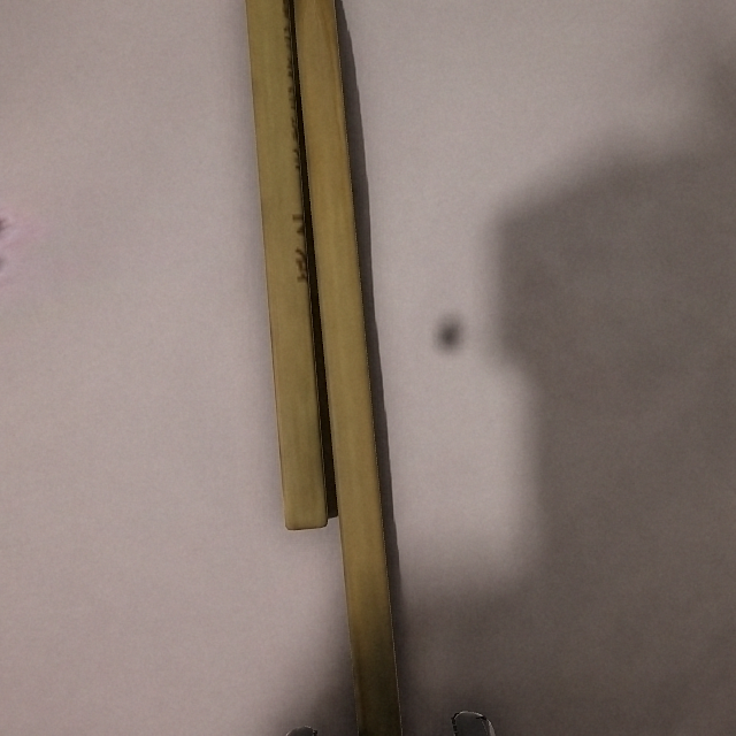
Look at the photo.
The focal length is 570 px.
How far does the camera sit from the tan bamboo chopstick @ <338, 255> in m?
Approx. 0.090 m.
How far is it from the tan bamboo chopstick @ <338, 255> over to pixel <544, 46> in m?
Approx. 0.051 m.
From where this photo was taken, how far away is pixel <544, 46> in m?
Approx. 0.097 m.
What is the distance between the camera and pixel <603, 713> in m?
Approx. 0.094 m.
